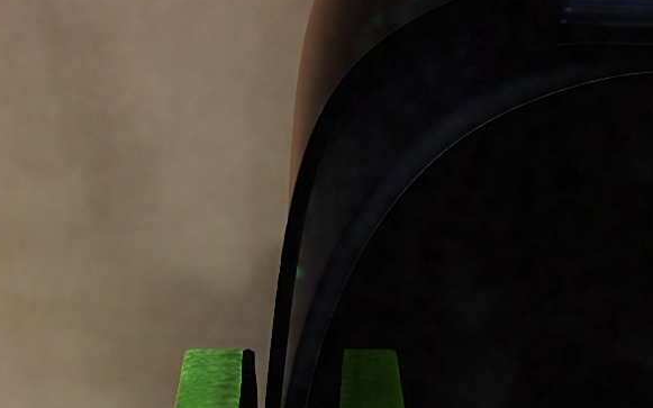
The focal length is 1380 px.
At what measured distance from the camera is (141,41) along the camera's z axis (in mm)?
258

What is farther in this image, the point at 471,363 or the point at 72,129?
the point at 72,129

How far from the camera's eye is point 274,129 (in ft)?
0.86

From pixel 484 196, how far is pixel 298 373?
6.0cm

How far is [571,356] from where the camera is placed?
0.619 feet

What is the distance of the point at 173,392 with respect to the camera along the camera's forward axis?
275 millimetres

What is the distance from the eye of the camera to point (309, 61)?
5.66 inches

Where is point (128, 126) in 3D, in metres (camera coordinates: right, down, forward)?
(-0.038, -0.015, 0.262)

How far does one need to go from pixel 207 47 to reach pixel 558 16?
155mm

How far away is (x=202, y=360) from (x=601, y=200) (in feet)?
0.19

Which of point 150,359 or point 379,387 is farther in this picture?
point 150,359

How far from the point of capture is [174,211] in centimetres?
26.6

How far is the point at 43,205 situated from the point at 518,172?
118 mm

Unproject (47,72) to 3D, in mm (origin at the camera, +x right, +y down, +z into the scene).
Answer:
(-52, -25, 259)

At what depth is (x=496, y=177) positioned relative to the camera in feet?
0.59

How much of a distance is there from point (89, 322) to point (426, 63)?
0.539ft

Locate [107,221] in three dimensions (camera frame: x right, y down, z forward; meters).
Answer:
(-0.042, 0.003, 0.266)

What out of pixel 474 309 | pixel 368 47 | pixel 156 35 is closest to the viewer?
pixel 368 47

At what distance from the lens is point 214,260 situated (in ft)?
0.88

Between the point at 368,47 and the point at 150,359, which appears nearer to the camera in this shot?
the point at 368,47

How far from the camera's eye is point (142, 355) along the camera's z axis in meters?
0.27

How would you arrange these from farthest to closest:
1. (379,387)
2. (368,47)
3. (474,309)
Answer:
(474,309) > (379,387) > (368,47)

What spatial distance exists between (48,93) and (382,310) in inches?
4.26
